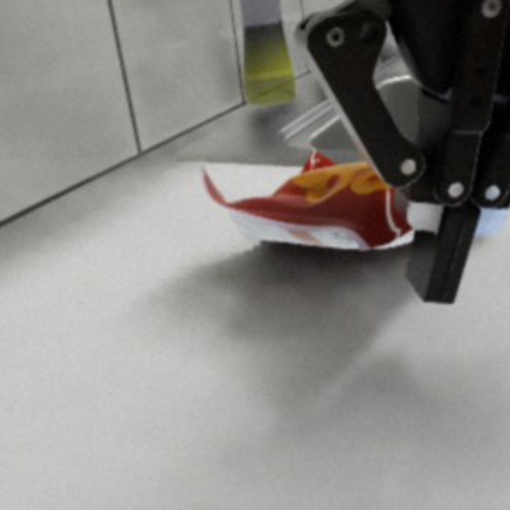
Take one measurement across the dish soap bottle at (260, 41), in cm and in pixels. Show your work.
Real size: about 4.9 cm
Edge pixels: (242, 45), (286, 37)
Size in the image = sqrt((286 - 242)^2 + (45 - 37)^2) = 45 px
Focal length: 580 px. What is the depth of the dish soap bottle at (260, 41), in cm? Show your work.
Distance from the camera = focal length * real size / size in the image = 580 * 4.9 / 45 = 63.2 cm
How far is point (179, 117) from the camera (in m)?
0.580
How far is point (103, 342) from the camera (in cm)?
25.2
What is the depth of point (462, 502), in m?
0.158
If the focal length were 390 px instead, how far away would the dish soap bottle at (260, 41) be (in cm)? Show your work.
Distance from the camera = focal length * real size / size in the image = 390 * 4.9 / 45 = 42.5 cm
